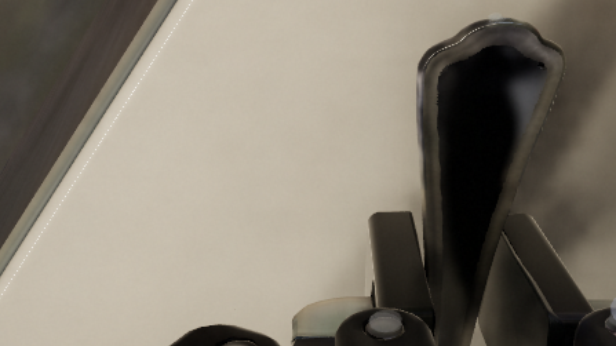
Q: Camera-to-spot at pixel column 320, row 59 range? Answer in a sentence.
A: The spot at pixel column 320, row 59 sits 178 mm from the camera.
Q: Work out whether the spot at pixel column 495, row 297 or the spot at pixel column 261, row 229 is the more distant one. Answer in a sentence.
A: Between the spot at pixel column 495, row 297 and the spot at pixel column 261, row 229, the more distant from the lens is the spot at pixel column 261, row 229.
Q: Is the camera more than 200 mm away from the spot at pixel column 449, row 343?
A: No.
Q: how far is it the spot at pixel column 495, row 297 to the spot at pixel column 261, row 229
Answer in a sentence.
A: Measured in 3D, the distance from the spot at pixel column 495, row 297 to the spot at pixel column 261, row 229 is 50 mm.
